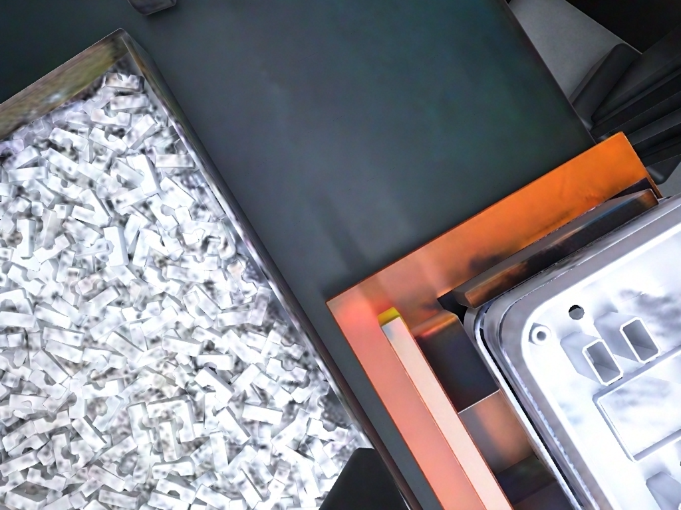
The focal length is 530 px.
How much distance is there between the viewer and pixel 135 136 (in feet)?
0.765

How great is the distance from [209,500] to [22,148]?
0.582 feet

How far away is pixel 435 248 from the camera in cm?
23.7

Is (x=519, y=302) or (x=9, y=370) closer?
(x=519, y=302)

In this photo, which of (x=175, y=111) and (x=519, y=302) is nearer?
(x=519, y=302)

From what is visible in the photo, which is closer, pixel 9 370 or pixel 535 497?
pixel 535 497

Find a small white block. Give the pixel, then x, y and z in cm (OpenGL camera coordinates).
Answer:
(141, 165), at (-8.5, 3.8, -22.5)

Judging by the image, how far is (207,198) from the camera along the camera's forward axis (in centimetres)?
22.9

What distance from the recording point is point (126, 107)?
9.21 inches

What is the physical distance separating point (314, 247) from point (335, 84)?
0.078 meters

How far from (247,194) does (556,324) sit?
14.8 cm

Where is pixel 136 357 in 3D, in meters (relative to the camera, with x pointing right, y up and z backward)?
(-0.087, -0.044, -0.225)

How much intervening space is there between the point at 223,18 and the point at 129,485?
0.218 metres

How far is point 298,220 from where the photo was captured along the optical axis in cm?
24.9

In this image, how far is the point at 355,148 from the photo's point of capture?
9.81 inches

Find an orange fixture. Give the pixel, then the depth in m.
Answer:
(427, 354), 0.206 m

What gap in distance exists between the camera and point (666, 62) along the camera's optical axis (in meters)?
0.525

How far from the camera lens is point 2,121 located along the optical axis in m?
0.232

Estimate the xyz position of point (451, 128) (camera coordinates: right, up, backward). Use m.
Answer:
(0.052, 0.060, -0.247)
